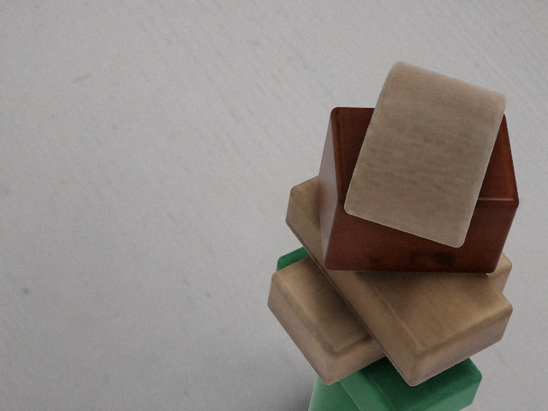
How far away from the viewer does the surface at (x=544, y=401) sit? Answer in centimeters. ~57.1 cm
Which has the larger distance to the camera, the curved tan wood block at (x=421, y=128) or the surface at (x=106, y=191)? The surface at (x=106, y=191)
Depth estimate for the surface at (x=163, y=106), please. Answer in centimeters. ~62.4 cm
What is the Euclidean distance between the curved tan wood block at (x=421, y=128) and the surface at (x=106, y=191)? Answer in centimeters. ~20.8 cm
